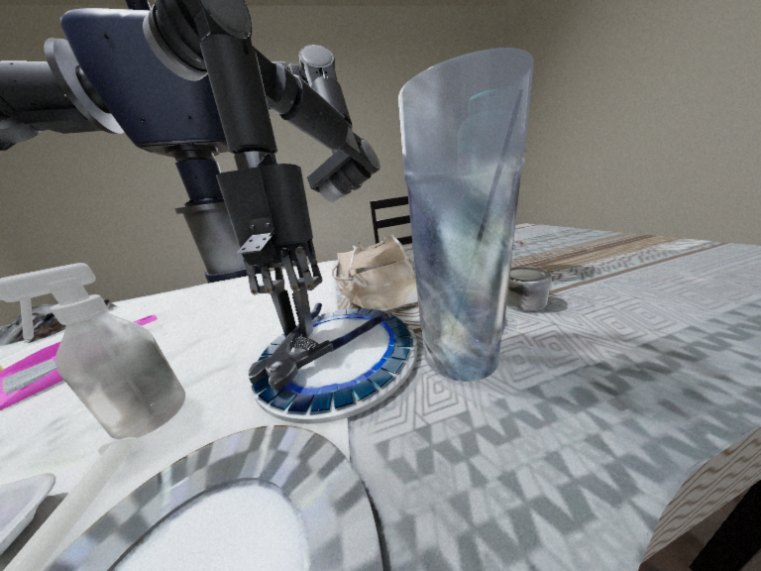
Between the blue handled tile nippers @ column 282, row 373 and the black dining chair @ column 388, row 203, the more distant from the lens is the black dining chair.
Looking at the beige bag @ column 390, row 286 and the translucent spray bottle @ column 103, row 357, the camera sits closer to the translucent spray bottle.
